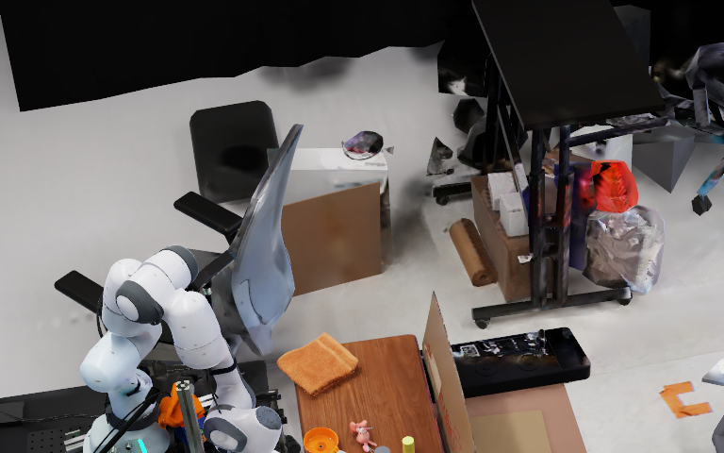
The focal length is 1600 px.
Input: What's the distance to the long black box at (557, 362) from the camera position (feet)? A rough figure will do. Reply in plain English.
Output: Seen from the camera, the long black box at (557, 362) lies at a depth of 15 ft.
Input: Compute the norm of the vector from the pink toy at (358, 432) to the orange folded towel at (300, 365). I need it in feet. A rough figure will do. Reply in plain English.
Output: The direct distance between the pink toy at (358, 432) and the orange folded towel at (300, 365) works out to 1 ft.
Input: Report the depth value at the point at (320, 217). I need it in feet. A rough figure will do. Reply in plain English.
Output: From the lens, the point at (320, 217) is about 18 ft away.
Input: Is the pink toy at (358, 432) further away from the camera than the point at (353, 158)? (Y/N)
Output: N
